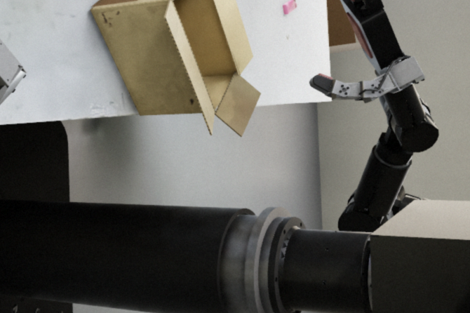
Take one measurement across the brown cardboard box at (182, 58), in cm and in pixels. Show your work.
True span ≈ 21.1 cm
Opposite edges: (125, 85), (244, 30)
Apparent span = √((244 − 125)² + (85 − 30)²) = 131 px
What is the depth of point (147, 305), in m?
0.92
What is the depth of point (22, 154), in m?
1.27
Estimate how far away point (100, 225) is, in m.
0.96
